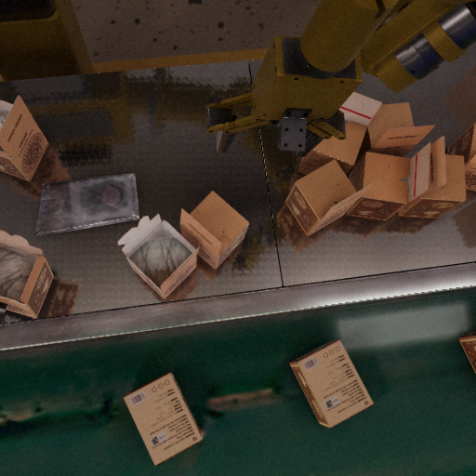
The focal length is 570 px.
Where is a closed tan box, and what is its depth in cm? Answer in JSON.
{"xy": [166, 408], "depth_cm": 79.1}
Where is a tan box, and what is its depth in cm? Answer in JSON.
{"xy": [209, 217], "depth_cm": 82.4}
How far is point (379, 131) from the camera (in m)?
0.878
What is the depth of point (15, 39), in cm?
103.4
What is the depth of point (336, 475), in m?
0.855
